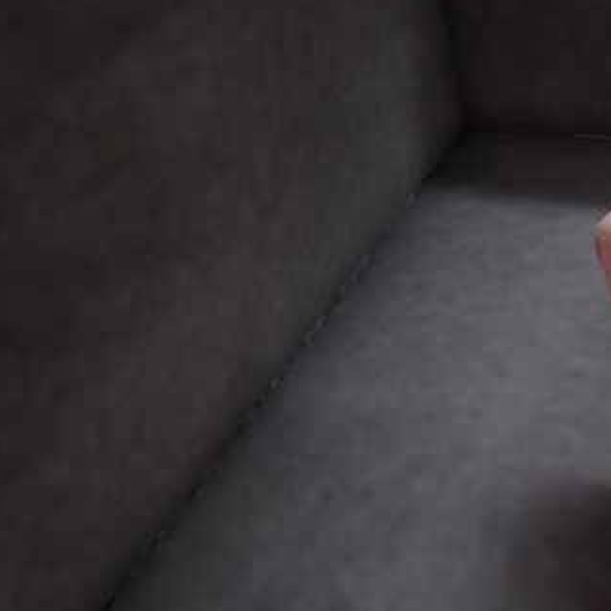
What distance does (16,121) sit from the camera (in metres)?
0.183

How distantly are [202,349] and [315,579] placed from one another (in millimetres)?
80

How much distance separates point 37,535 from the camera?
220 mm

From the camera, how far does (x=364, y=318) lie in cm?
30.9

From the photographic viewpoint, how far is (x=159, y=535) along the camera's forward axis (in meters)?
0.264

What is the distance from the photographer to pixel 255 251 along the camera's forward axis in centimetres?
27.1

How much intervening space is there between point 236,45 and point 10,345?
0.380 feet

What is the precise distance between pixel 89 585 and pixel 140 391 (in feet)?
0.203

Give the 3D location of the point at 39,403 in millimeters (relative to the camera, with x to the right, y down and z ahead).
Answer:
(-73, 27, 209)

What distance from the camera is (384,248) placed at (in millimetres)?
335

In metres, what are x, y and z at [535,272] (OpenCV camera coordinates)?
(0.086, -0.013, 0.300)

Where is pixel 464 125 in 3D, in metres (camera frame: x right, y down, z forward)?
(0.077, -0.089, 0.380)

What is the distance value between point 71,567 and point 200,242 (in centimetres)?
10.7

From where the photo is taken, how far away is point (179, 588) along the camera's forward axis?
0.815 feet

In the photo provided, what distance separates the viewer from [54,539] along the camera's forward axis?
0.226 m

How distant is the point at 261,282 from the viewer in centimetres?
27.8
